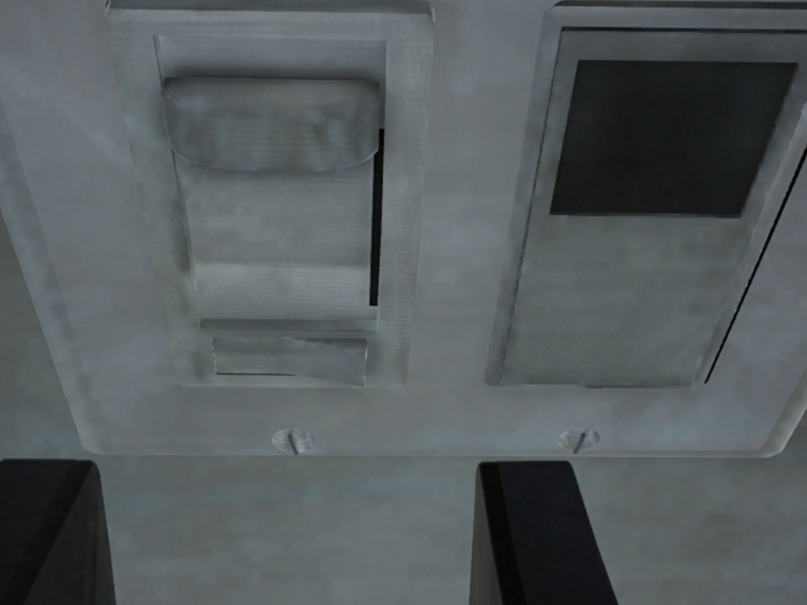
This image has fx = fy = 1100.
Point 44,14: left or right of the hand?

Relative to the end effector, point 44,14 falls on the left.

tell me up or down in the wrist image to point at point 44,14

Judging by the wrist camera, the tool tip reaches alignment with point 44,14 by moving up.

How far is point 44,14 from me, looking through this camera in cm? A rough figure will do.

Seen from the camera, point 44,14 lies at a depth of 11 cm.

